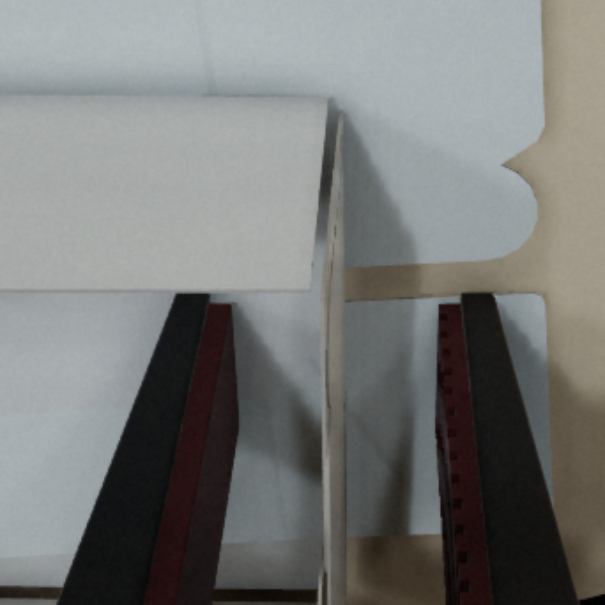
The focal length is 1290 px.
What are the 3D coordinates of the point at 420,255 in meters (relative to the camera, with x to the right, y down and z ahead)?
(0.016, -0.006, 0.171)

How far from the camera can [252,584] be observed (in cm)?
20.5

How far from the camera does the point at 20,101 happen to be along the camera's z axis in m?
0.159

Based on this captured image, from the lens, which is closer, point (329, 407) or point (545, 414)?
point (329, 407)

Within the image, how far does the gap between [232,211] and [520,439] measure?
0.138ft

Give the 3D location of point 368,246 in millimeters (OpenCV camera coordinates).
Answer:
(9, -7, 171)

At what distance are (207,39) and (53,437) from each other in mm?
67

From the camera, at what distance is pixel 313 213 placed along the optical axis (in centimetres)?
13.6

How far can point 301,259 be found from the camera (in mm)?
129

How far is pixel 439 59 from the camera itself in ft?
0.510

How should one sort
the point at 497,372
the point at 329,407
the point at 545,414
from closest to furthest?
1. the point at 329,407
2. the point at 497,372
3. the point at 545,414

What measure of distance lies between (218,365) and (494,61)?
0.051 meters

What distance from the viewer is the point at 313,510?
0.195 m

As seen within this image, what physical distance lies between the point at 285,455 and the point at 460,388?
4.2 centimetres

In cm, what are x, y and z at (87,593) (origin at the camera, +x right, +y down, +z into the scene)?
(-2.1, 2.8, 12.9)

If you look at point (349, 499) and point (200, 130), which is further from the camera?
point (349, 499)

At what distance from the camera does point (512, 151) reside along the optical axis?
6.34 inches

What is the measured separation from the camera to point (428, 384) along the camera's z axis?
18.1cm

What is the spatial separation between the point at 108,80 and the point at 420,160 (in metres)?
0.040

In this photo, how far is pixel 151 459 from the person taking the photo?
146mm

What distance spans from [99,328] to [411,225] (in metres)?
0.046

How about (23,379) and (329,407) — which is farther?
(23,379)

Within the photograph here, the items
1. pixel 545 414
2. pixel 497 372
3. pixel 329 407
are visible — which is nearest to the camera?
pixel 329 407
